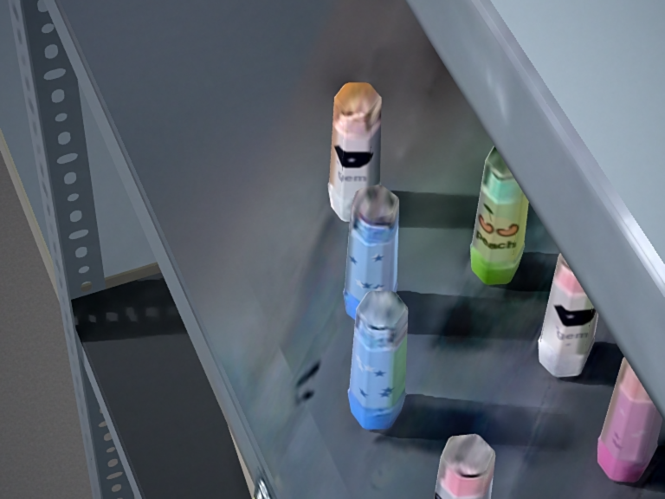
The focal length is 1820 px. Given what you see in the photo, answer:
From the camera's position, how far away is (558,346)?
750 mm

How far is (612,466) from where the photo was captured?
0.726 meters

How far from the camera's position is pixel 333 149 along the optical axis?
2.595 feet

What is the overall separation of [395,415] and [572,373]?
0.080m

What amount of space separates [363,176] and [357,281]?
2.20 inches

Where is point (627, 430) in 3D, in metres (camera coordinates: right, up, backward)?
(0.115, -0.071, -0.706)

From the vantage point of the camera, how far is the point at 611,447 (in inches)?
28.38

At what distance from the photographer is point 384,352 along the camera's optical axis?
707mm

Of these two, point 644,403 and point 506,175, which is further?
point 506,175

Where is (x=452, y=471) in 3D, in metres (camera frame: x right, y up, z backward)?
(0.043, -0.080, -0.657)

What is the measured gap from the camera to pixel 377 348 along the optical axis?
0.705 m

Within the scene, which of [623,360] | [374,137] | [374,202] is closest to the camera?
[623,360]

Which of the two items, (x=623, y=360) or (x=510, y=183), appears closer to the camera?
(x=623, y=360)

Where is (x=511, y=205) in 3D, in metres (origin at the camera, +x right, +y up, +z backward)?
(0.074, 0.018, -0.756)

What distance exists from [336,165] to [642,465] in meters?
0.187

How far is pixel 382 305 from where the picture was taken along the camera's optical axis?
2.298 feet

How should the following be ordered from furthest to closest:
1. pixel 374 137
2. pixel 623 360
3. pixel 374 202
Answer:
pixel 374 137 → pixel 374 202 → pixel 623 360

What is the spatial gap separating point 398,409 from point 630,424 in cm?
9.8

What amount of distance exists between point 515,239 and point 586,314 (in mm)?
56

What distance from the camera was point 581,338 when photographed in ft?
2.445

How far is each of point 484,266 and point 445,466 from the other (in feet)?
0.488

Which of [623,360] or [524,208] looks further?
[524,208]

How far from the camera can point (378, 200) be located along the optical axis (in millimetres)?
733
